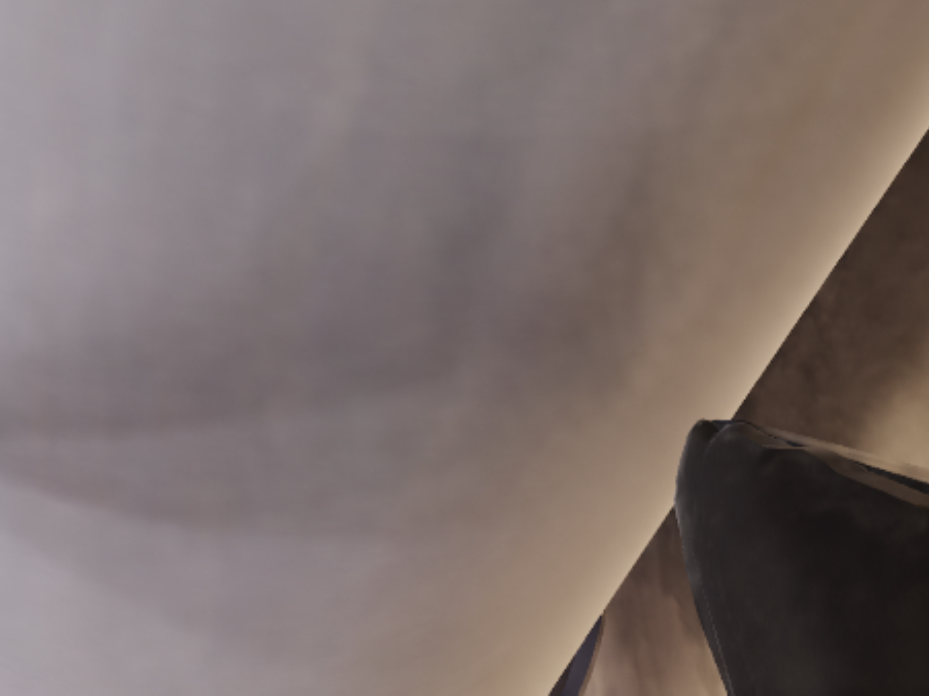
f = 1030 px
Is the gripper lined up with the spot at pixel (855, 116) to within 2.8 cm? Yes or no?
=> no
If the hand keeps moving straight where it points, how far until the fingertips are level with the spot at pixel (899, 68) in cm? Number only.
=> 2.0
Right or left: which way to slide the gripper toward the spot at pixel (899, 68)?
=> right
